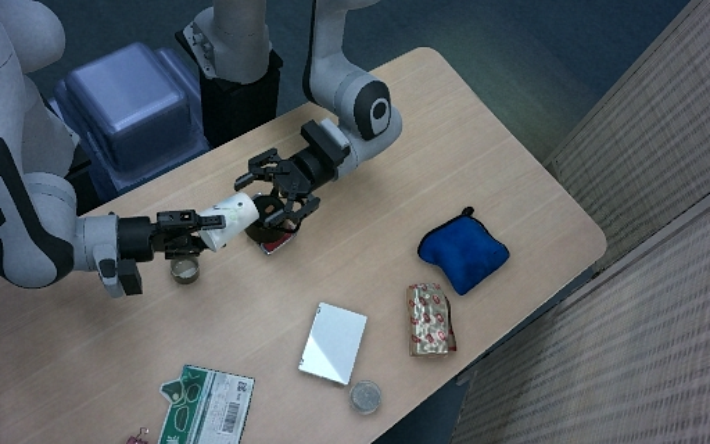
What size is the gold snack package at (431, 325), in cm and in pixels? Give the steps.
Actual span ≈ 15.3 cm
Edges: (429, 283), (433, 357)
Span in pixels = √((433 − 429)² + (357 − 283)²) = 74 px
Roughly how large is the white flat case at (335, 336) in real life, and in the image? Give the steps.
Actual span ≈ 14.1 cm
Edges: (322, 377), (344, 309)
Span in pixels = √((344 − 322)² + (377 − 309)²) = 71 px
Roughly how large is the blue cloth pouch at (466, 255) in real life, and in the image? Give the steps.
Actual span ≈ 14.8 cm
Edges: (441, 225), (485, 277)
Span in pixels = √((485 − 441)² + (277 − 225)²) = 68 px
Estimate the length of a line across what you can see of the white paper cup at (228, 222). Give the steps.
Actual span ≈ 6.1 cm
Edges: (215, 205), (238, 234)
Span in pixels = √((238 − 215)² + (234 − 205)²) = 37 px
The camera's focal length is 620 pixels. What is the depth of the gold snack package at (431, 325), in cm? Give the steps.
Depth = focal length × actual span / span in pixels = 620 × 15.3 / 74 = 128.2 cm
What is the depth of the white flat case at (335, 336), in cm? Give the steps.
Depth = focal length × actual span / span in pixels = 620 × 14.1 / 71 = 123.1 cm
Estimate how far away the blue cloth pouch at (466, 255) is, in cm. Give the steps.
Depth = focal length × actual span / span in pixels = 620 × 14.8 / 68 = 134.9 cm
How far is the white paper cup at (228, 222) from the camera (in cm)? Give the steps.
Depth = focal length × actual span / span in pixels = 620 × 6.1 / 37 = 102.2 cm
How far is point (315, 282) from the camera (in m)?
1.273
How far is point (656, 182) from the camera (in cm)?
174.7
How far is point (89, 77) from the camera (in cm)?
136.2
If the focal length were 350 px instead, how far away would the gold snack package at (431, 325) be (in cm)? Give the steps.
Depth = focal length × actual span / span in pixels = 350 × 15.3 / 74 = 72.4 cm
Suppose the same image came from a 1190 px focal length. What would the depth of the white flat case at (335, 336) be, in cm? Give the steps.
Depth = focal length × actual span / span in pixels = 1190 × 14.1 / 71 = 236.3 cm
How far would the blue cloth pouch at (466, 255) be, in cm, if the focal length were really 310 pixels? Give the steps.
Depth = focal length × actual span / span in pixels = 310 × 14.8 / 68 = 67.5 cm
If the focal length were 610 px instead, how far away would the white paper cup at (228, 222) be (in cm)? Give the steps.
Depth = focal length × actual span / span in pixels = 610 × 6.1 / 37 = 100.6 cm
